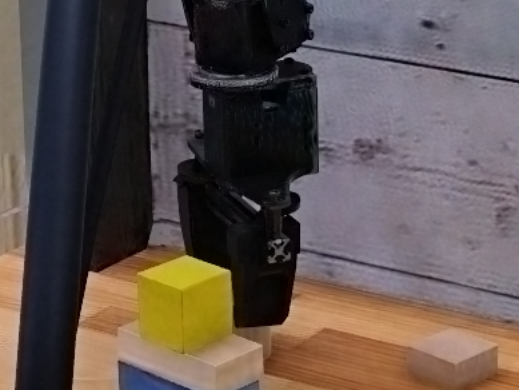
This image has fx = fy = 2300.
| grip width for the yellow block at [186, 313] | 4 centimeters |
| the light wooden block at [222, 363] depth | 96 centimeters |
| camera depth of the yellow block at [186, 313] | 96 centimeters |
